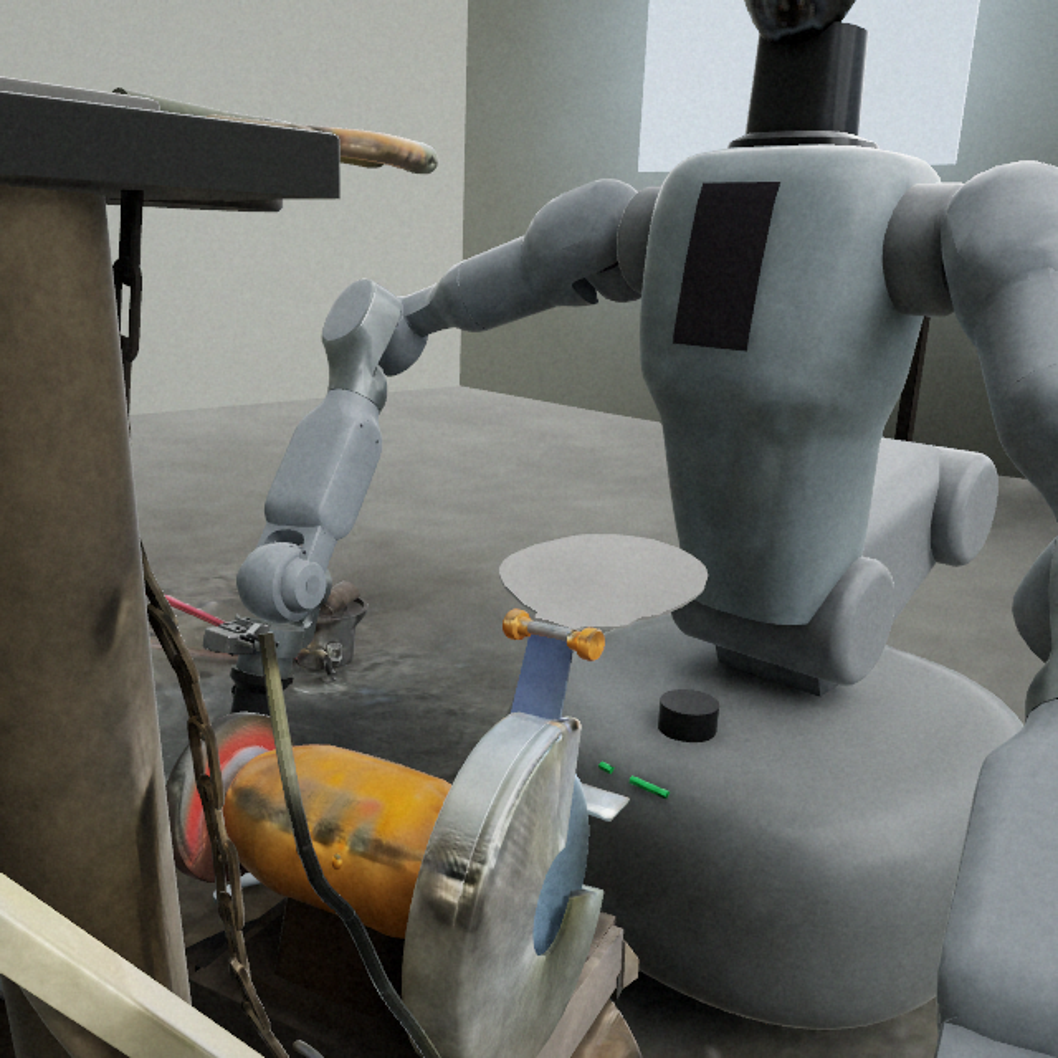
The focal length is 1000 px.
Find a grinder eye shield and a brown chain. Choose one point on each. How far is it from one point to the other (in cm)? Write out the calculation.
Grinder eye shield: at (579, 579), depth: about 63.3 cm
Brown chain: at (232, 918), depth: about 53.2 cm
Gap in the image plane: about 25.7 cm
Depth gap = 63.3 - 53.2 = 10.1 cm
Distance = sqrt(gap in the image plane^2 + depth gap^2) = sqrt(25.7^2 + 10.1^2) = 27.6 cm
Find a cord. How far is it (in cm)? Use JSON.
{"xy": [286, 757], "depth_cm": 34.6}
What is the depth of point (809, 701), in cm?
109.1
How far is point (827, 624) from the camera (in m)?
1.014
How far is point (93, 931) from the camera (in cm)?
41.0
